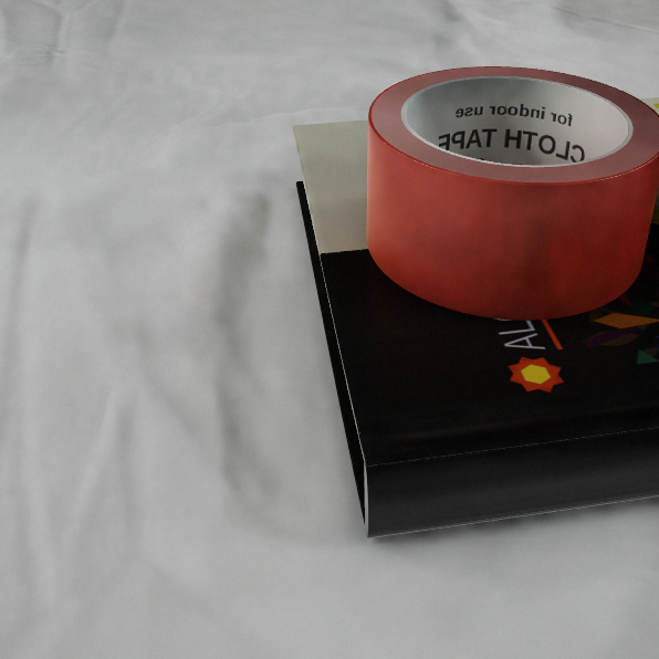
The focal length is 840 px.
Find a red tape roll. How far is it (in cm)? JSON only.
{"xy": [550, 198], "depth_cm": 24.1}
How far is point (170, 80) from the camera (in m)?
0.53
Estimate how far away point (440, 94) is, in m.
0.31
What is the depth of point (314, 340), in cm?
30.4
